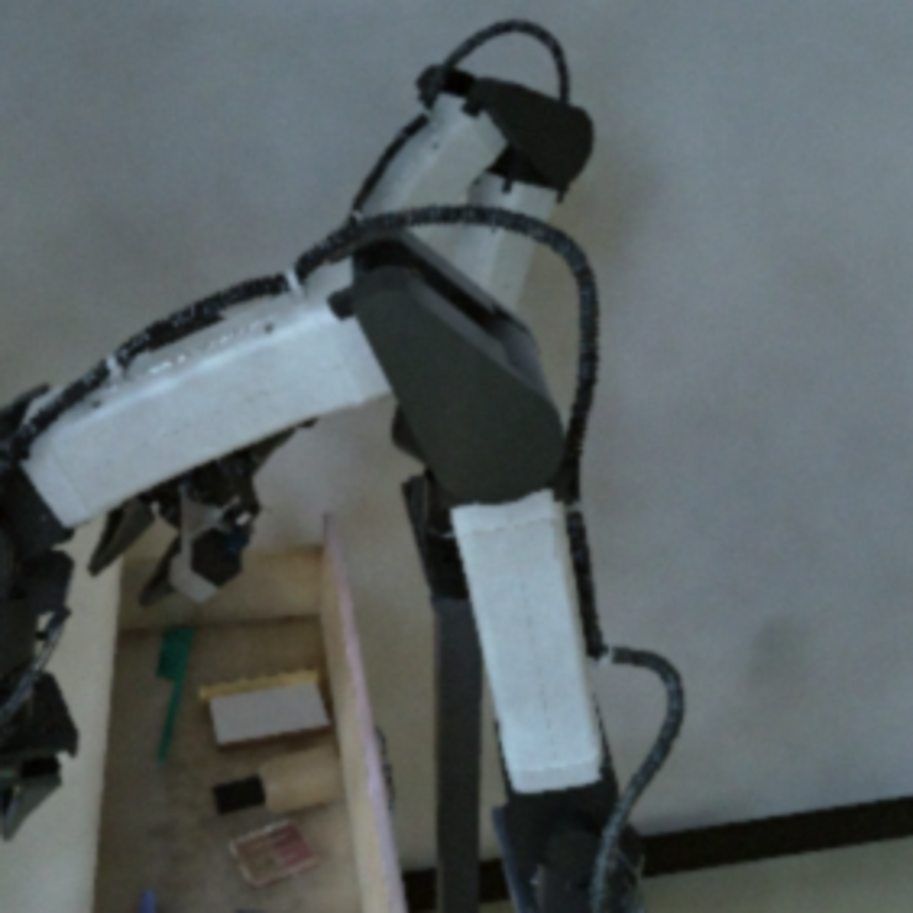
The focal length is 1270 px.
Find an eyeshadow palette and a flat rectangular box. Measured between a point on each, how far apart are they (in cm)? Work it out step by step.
Eyeshadow palette: pixel (293, 859), depth ≈ 103.1 cm
Flat rectangular box: pixel (254, 707), depth ≈ 119.0 cm
Offset in the image plane ≈ 10.7 cm
Depth offset = 119.0 - 103.1 = 15.9 cm
Straight-line distance = √(offset in the image plane² + depth offset²) = √(10.7² + 15.9²) = 19.2 cm
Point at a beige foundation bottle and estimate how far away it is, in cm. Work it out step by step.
Location: (309, 788)
Edge pixels: (265, 788), (339, 769)
Apparent span = √((339 - 265)² + (788 - 769)²) = 76 px
Actual span ≈ 6.5 cm
Depth = focal length × actual span / apparent span = 1270 × 6.5 / 76 = 108.6 cm
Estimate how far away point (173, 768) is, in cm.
114.4
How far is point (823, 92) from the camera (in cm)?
122.8
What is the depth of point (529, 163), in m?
1.003
